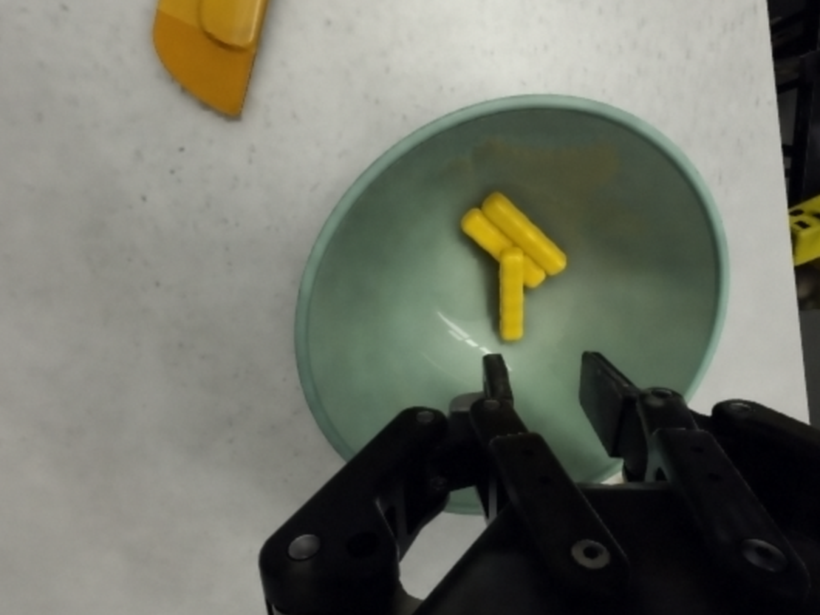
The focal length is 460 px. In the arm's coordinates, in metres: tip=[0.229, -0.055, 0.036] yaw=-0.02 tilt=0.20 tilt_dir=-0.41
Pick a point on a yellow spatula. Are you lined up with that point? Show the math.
Yellow spatula: at (225, 13)
Spot straight below the gripper: (480, 299)
Offset right in the picture ≈ -0.105 m
Offset up in the picture ≈ 0.131 m
Picture right, in the arm's axes = (cos(yaw), sin(yaw)) = (cos(-0.02), sin(-0.02)) = (1.000, -0.020)
Picture up, in the arm's axes = (-sin(yaw), cos(yaw)) = (0.020, 1.000)
Move = offset right × picture right + offset up × picture up = -0.105 × (1.000, -0.020) + 0.131 × (0.020, 1.000) = (-0.102, 0.133) m
New position = tip + move = (0.229, -0.055) + (-0.102, 0.133) = (0.127, 0.078) m
Length of the move = √((-0.102)² + 0.133²) = 0.168 m
Lined up (within 0.02 m)? 0.168 ≥ 0.02, so no
